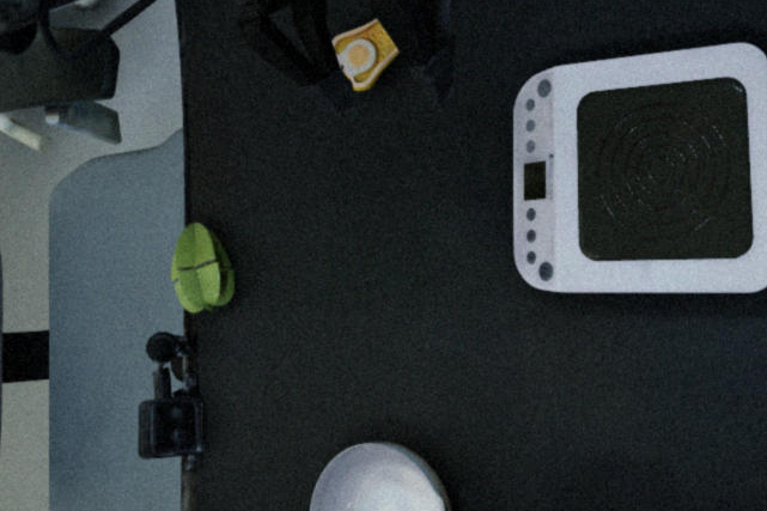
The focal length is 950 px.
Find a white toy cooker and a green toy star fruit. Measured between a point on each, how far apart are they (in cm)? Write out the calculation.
White toy cooker: pixel (706, 200), depth ≈ 58.8 cm
Green toy star fruit: pixel (209, 281), depth ≈ 78.1 cm
Gap in the image plane ≈ 36.8 cm
Depth gap = 78.1 - 58.8 = 19.3 cm
Distance = √(gap in the image plane² + depth gap²) = √(36.8² + 19.3²) = 41.6 cm
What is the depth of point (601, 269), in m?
0.615
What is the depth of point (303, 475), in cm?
74.4
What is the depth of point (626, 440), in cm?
62.4
